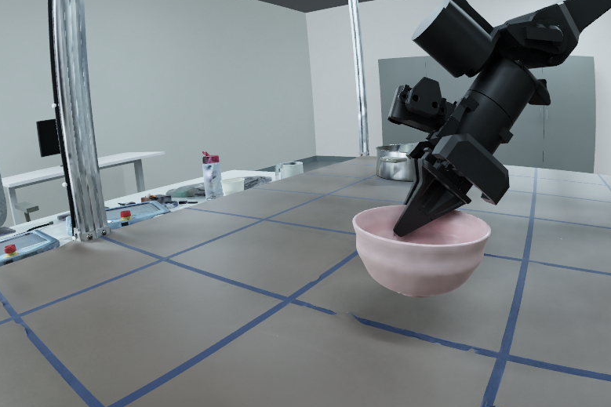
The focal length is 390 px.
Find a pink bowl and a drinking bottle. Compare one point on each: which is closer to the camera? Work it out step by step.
Pink bowl: at (448, 236), depth: about 34.2 cm
Drinking bottle: at (214, 175), depth: about 132.1 cm
Depths: 34.2 < 132.1
Closer to the camera: pink bowl
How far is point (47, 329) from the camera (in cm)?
39.6
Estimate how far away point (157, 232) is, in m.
0.74
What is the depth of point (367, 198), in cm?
87.5
